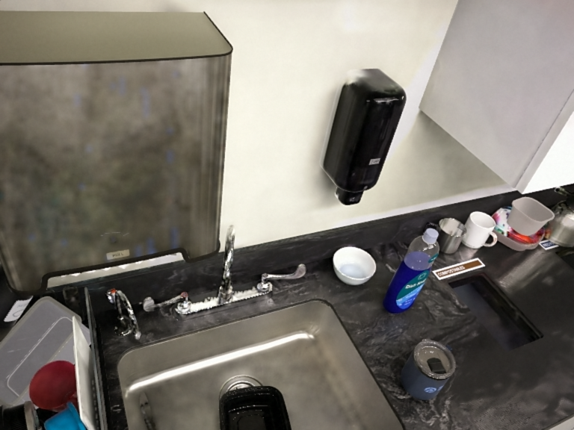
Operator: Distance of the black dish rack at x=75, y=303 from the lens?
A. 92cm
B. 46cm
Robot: A
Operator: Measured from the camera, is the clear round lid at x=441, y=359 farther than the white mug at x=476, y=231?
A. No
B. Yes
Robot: A
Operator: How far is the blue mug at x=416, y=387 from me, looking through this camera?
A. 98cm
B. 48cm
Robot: A
